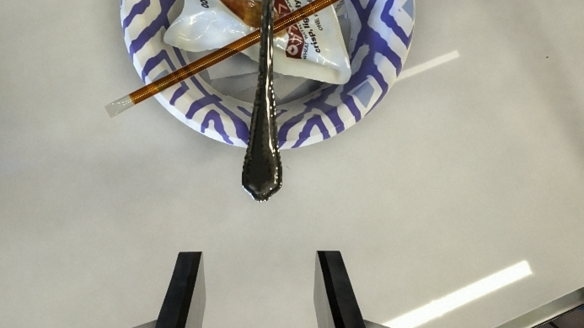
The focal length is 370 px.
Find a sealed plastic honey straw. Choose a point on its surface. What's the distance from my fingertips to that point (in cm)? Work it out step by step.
Where the fingertips would meet: pixel (260, 271), depth ≈ 11.9 cm
Sealed plastic honey straw: pixel (143, 93), depth ≈ 17.4 cm
Ahead = object depth - fingertip depth = 17.4 - 11.9 = 5.5 cm
Right of the fingertips ≈ -5.5 cm
Down from the fingertips ≈ -6.3 cm
Distance = sqrt(ahead^2 + right^2 + down^2) = sqrt(5.5^2 + (-5.5)^2 + (-6.3)^2) = 10.0 cm
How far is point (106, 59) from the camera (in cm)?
21.7
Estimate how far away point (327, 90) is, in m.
0.208
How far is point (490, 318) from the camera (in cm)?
21.1
